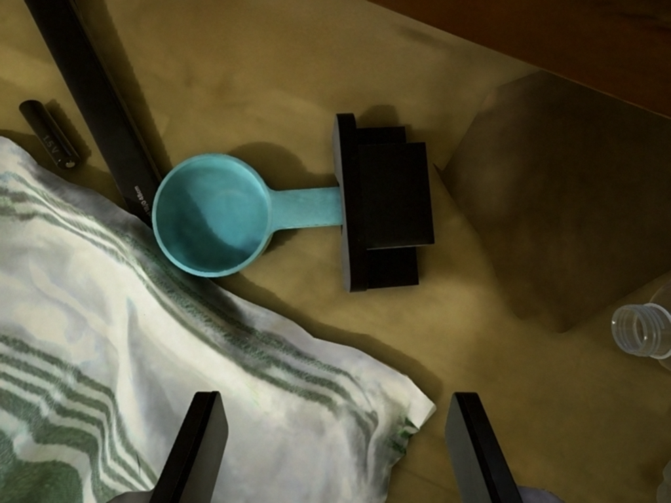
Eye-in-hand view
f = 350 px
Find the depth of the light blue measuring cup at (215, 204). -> Around 0.233 m.
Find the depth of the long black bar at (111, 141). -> Around 0.227 m.
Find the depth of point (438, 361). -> Around 0.224 m.
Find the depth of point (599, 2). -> Around 0.081 m.
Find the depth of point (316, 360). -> Around 0.209 m.
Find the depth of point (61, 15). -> Around 0.226 m.
